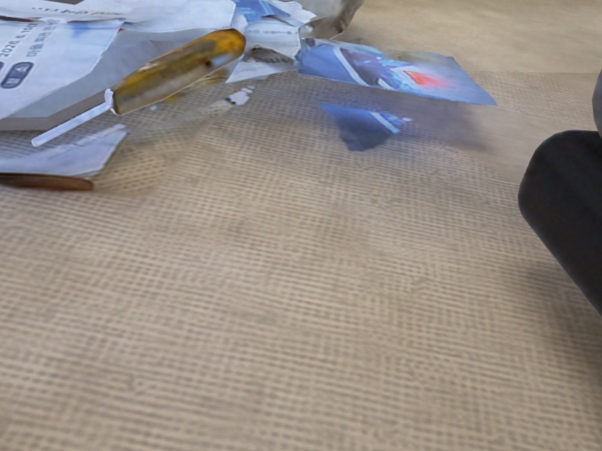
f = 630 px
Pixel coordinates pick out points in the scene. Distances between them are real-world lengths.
Question: Give me the direct distance from point (x=249, y=10) to point (x=149, y=24).
Answer: 13.2 cm

Question: I want to know how far point (x=538, y=164) is from the camera.
Answer: 38.1 cm

Question: Quick one: point (x=249, y=10) or point (x=149, y=24), which is farther out from the camera?
Answer: point (x=249, y=10)

Question: Depth to point (x=425, y=68), please.
Answer: 64.5 cm

Question: Is point (x=91, y=97) nearer than 25 cm to the camera or not? Reply YES or NO.
Answer: NO

Question: From where the camera stands, is point (x=85, y=45) or point (x=573, y=143) closer?
Answer: point (x=573, y=143)

Question: Let me check the distance from point (x=425, y=68) to point (x=91, y=97).
Answer: 32.9 cm

